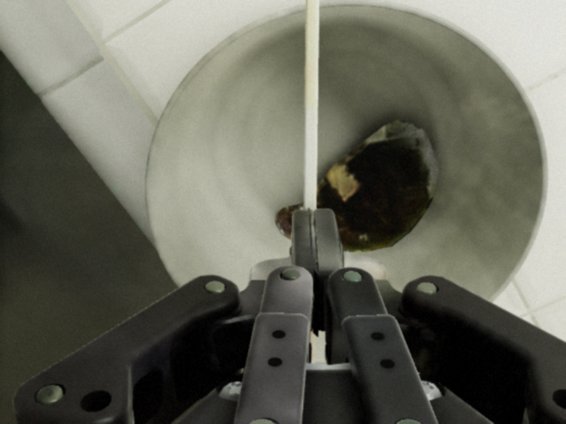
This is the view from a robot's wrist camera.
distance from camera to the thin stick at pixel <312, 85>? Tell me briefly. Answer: It's 191 mm away.
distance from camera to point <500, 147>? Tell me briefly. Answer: It's 260 mm away.
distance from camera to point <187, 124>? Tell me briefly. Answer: It's 259 mm away.
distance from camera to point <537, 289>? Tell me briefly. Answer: It's 336 mm away.
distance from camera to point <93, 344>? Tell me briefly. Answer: It's 145 mm away.
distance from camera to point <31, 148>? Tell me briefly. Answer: It's 1309 mm away.
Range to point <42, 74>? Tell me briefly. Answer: Roughly 288 mm from the viewpoint.
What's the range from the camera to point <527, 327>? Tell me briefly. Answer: 150 mm, roughly.
